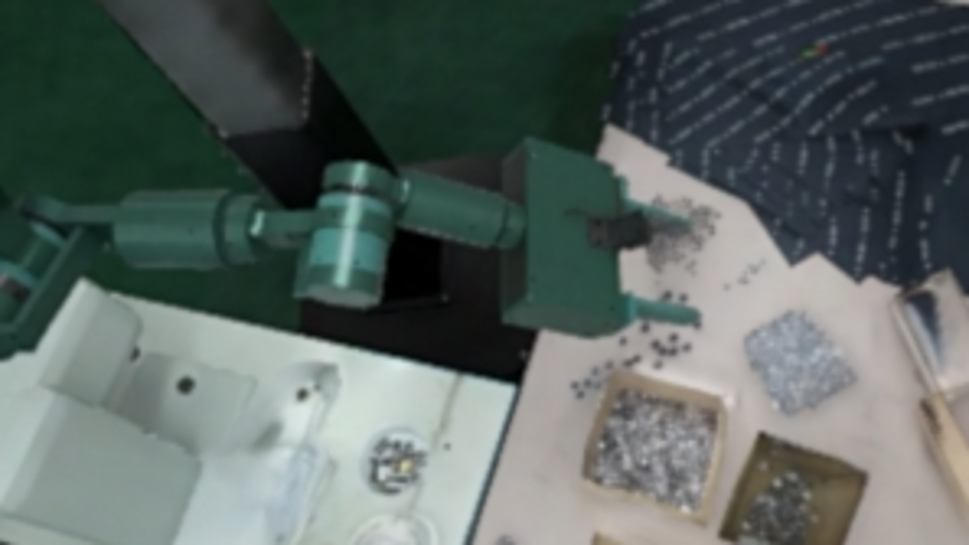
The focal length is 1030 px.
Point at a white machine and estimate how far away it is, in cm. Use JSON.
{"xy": [164, 465], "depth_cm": 135.4}
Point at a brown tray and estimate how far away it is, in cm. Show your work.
Location: (774, 448)
Opposite edges: (738, 483), (851, 525)
Span in pixels = √((851 - 738)² + (525 - 483)²) = 121 px
True span ≈ 14.4 cm
Distance from the camera = focal length · true span / span in pixels = 1030 · 14.4 / 121 = 122.6 cm
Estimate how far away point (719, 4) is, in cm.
161.0
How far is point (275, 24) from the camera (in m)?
1.38
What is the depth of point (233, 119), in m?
1.41
